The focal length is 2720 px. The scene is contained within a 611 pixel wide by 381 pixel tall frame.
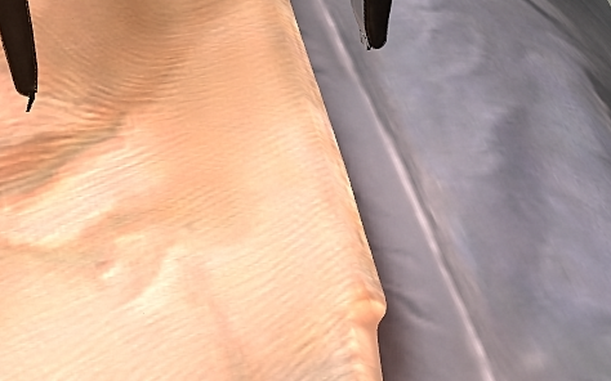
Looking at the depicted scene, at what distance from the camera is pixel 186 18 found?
0.690 m

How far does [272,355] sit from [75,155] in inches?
3.44

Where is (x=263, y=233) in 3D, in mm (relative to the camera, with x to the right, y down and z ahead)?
(-10, 10, 622)

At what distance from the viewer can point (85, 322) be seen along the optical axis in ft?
1.971

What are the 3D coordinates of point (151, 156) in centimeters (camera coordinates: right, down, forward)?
(-3.7, -0.8, 64.7)

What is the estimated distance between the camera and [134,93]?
666 mm

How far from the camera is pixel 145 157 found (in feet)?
2.121

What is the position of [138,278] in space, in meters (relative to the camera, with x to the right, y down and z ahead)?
(-0.038, 0.020, 0.612)

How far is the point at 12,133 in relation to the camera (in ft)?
2.144

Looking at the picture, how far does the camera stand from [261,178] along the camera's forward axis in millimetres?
639

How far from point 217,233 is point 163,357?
0.043 m

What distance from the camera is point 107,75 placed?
67.1cm

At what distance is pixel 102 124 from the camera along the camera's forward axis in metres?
0.656

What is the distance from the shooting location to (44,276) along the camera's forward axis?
2.014 ft
